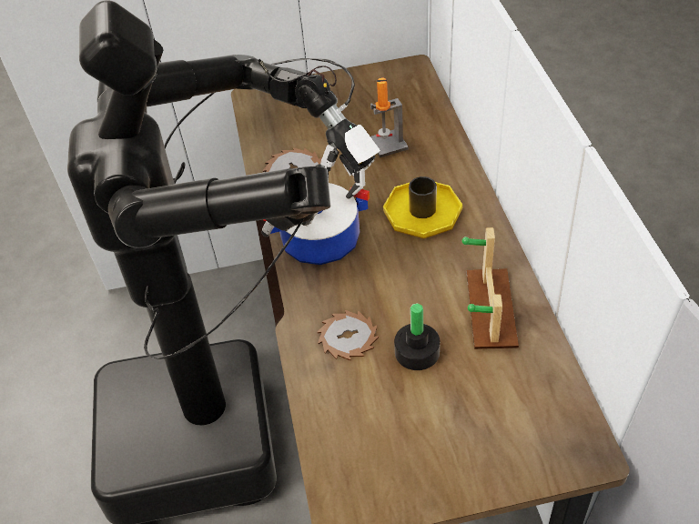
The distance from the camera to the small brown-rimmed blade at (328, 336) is 1.75 metres.
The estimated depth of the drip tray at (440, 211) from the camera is 1.97 metres.
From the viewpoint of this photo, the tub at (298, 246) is 1.86 metres away.
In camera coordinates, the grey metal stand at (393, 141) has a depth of 2.15 metres.
